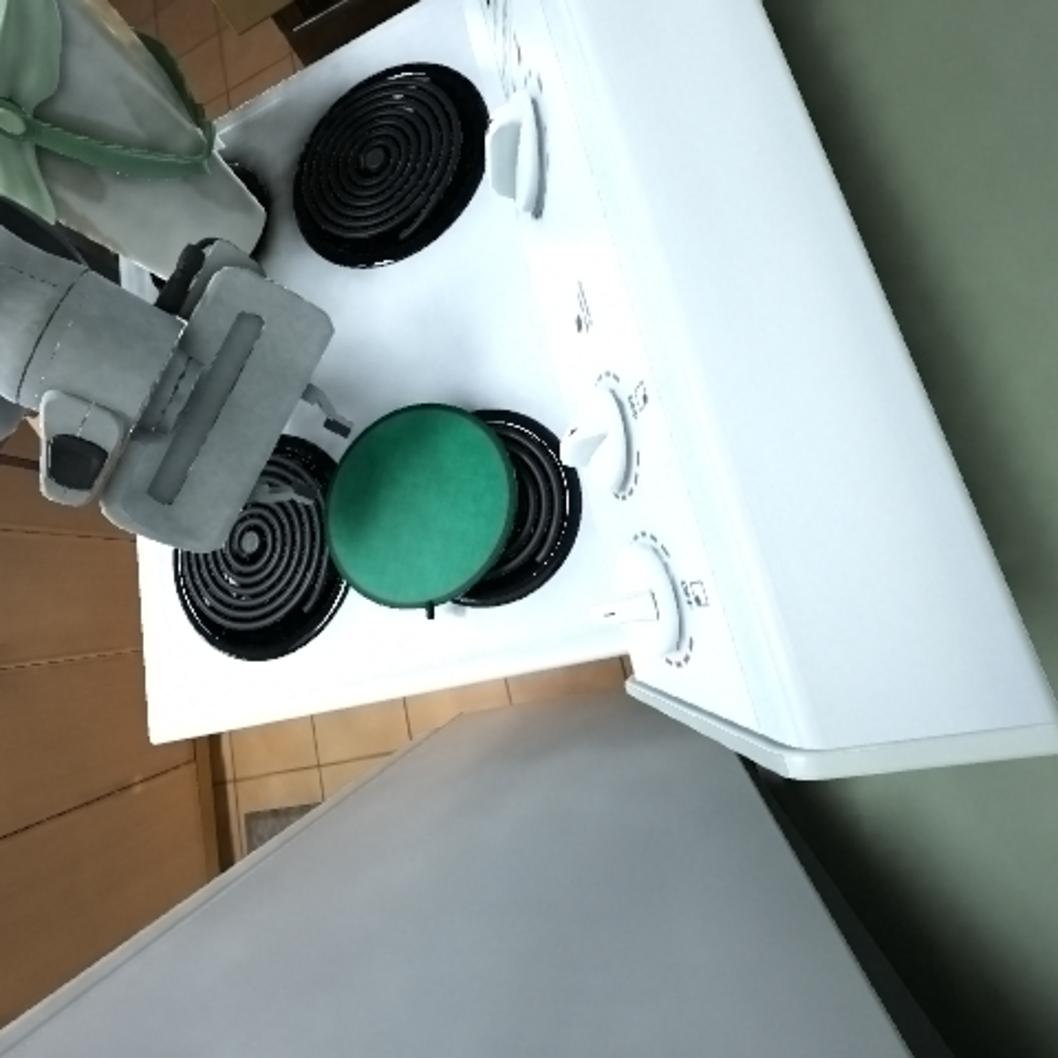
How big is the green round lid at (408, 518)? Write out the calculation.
Physical size: about 19.7 cm
Edges: (346, 581), (495, 432)
Size in pixels = sqrt((495 - 346)^2 + (581 - 432)^2) = 211 px
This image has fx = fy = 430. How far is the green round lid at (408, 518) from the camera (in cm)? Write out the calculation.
Depth = focal length * physical size / size in pixels = 430 * 19.7 / 211 = 40.1 cm
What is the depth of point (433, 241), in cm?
45.5
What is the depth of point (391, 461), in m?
0.405
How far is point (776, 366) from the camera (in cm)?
12.2
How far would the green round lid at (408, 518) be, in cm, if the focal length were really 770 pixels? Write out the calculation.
Depth = focal length * physical size / size in pixels = 770 * 19.7 / 211 = 71.9 cm
